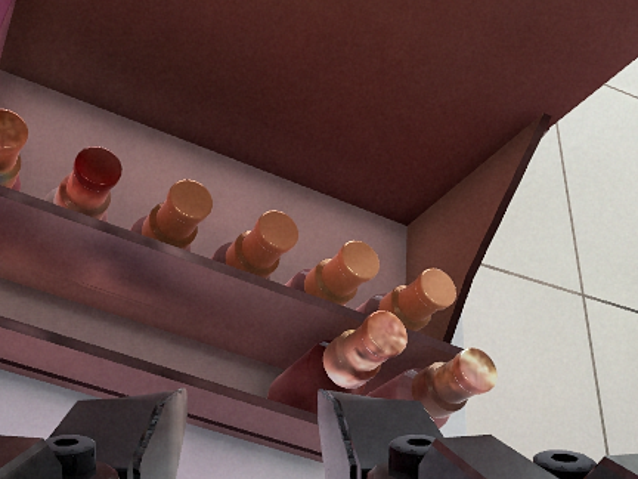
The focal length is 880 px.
For this image, determine the depth of the spot at x=411, y=466. Tell me briefly.
Maybe 8.3 cm.
Camera-to-spot at x=61, y=442 range? Tell me briefly.
About 8.4 cm from the camera.
camera to the spot at x=632, y=401 distance pls
Tell me briefly.
About 147.8 cm.
